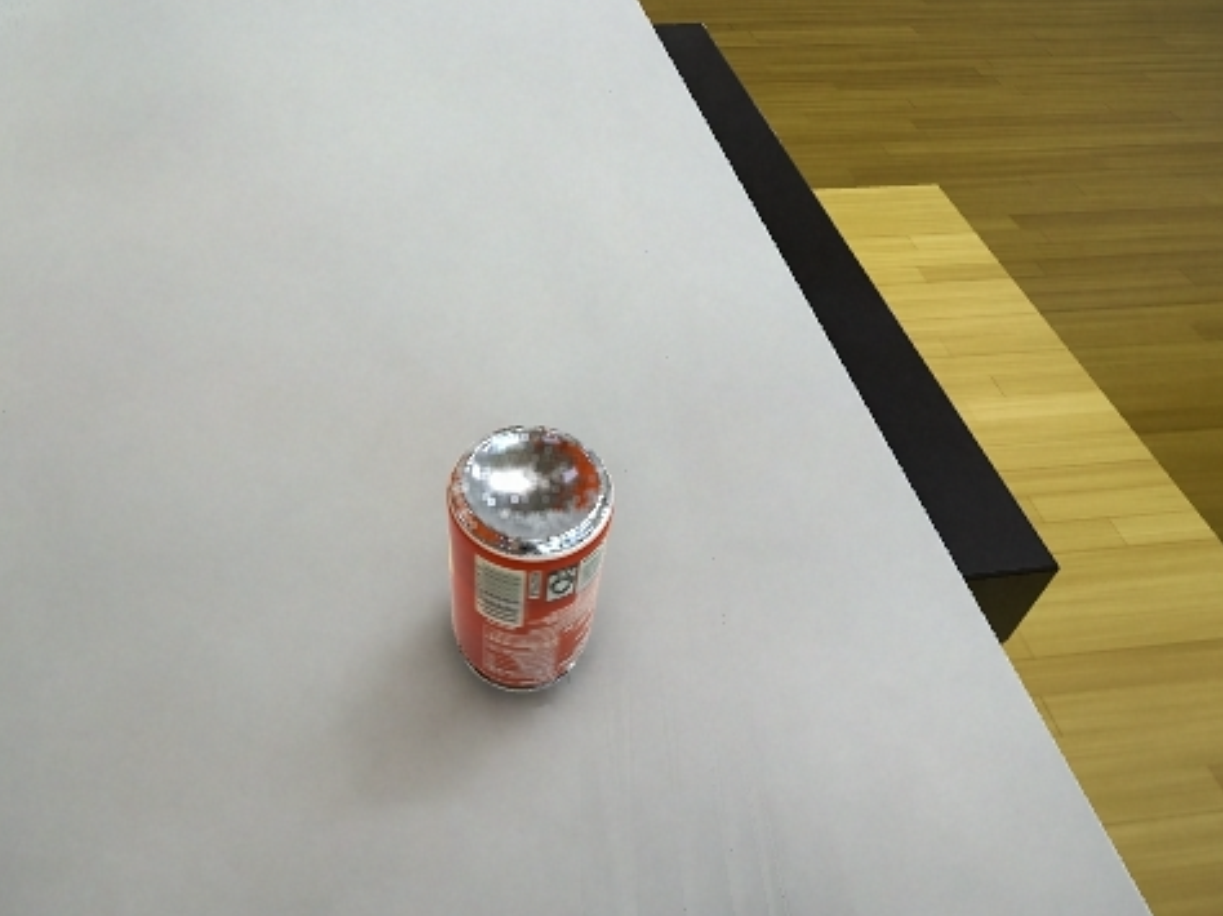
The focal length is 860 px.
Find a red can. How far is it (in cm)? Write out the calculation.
Pixel: (527, 481)
Edges: (448, 558), (603, 558)
Apparent span = 603 - 448 = 155 px
True span ≈ 5.3 cm
Depth = focal length * true span / apparent span = 860 * 5.3 / 155 = 29.4 cm
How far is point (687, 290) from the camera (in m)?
0.518
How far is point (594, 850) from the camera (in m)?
0.304
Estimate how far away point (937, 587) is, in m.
0.382
